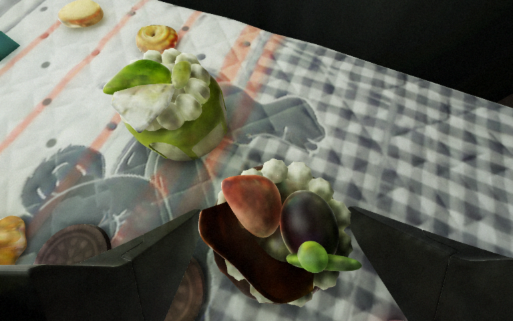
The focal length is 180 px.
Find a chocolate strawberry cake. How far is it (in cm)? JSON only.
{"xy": [274, 262], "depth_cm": 6.6}
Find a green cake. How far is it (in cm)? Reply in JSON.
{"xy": [196, 118], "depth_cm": 10.9}
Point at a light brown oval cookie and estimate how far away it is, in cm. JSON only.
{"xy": [84, 10], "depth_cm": 18.9}
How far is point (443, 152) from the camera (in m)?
0.138
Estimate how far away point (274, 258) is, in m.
0.068
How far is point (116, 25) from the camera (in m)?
0.195
